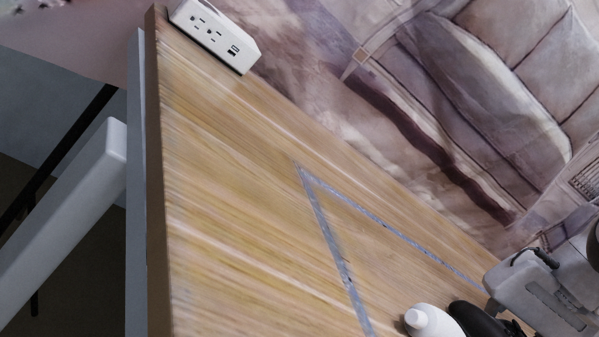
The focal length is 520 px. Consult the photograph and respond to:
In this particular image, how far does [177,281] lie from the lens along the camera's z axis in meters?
0.324

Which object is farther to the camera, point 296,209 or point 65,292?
point 65,292

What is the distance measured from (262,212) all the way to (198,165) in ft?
0.252

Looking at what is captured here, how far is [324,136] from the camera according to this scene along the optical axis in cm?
92.8

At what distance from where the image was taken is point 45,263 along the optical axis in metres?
0.531

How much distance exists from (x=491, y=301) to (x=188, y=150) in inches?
19.41

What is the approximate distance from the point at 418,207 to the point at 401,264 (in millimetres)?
396

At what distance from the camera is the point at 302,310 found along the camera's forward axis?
16.18 inches

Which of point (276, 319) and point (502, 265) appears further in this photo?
point (502, 265)

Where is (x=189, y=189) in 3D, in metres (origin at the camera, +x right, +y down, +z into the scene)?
(-0.090, 0.017, 0.422)

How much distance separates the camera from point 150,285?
1.099ft

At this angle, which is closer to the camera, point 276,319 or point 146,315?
point 146,315

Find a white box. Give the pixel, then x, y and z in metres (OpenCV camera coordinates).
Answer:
(205, 20), at (-0.134, -0.210, 0.734)

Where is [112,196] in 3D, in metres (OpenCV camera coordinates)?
(-0.183, 0.028, 0.504)

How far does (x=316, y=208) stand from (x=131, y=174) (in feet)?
0.768

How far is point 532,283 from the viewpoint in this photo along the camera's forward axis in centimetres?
69.2

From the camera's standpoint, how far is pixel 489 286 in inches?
27.42

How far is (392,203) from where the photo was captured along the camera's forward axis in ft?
3.058
